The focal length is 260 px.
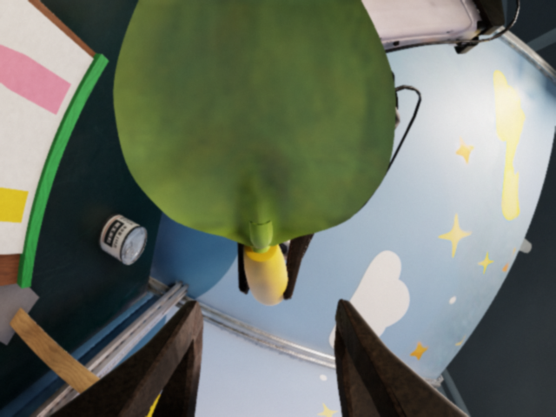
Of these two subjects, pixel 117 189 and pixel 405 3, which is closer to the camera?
pixel 405 3

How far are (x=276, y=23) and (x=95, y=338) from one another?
647 mm

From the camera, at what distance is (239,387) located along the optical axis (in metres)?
0.484

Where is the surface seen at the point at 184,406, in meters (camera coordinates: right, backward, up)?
(-0.035, -0.075, -0.074)

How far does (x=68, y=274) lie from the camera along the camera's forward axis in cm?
31.7

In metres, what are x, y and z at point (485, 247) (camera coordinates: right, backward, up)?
(0.541, -0.536, -0.101)

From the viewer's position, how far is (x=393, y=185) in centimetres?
55.4

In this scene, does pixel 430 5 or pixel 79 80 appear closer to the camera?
pixel 79 80

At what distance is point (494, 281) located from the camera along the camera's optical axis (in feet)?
1.782

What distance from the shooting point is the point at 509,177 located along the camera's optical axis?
0.495 m

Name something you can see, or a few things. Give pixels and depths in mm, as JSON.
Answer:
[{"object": "round food tin", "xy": [114, 231], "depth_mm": 377}, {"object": "green toy trowel", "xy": [273, 77], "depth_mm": 47}]

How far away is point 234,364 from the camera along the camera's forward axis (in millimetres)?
550

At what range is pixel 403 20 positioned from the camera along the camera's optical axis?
197 mm

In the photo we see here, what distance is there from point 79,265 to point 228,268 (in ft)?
1.230

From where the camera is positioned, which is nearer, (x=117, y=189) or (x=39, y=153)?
(x=39, y=153)

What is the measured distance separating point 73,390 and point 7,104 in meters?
0.407

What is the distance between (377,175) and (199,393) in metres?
0.558

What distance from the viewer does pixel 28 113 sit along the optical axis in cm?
12.2
